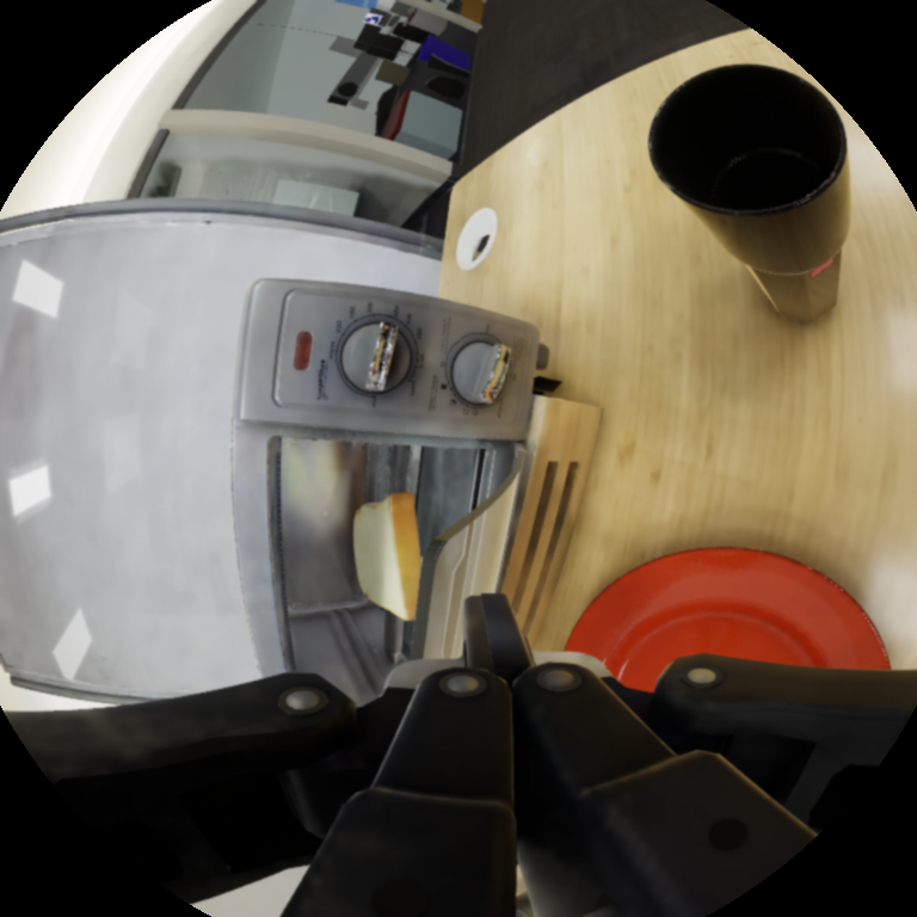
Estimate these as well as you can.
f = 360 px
how far in front of the tool tip is pixel column 559, row 196, along the approach
[inches] No need to be exact.
7
Is the arm lined up on pixel column 468, row 359, give or take 2 in? (Y/N)
N
Along the approach axis only, how far from the fingertips to pixel column 468, row 359 in inches? No need to be exact.
4
